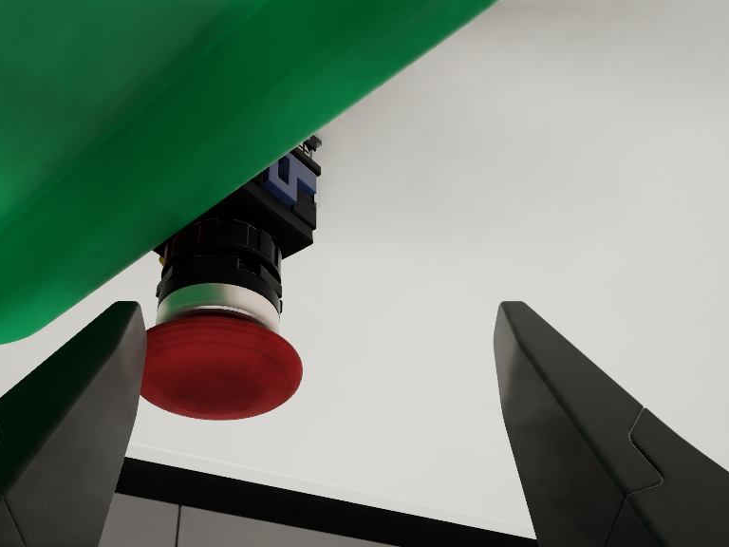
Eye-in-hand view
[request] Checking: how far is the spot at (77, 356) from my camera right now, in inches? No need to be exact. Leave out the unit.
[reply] 5
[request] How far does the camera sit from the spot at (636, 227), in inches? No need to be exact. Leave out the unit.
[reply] 10
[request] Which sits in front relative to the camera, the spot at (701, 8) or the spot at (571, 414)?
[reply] spot at (571, 414)
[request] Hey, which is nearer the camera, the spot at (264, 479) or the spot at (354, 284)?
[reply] spot at (354, 284)
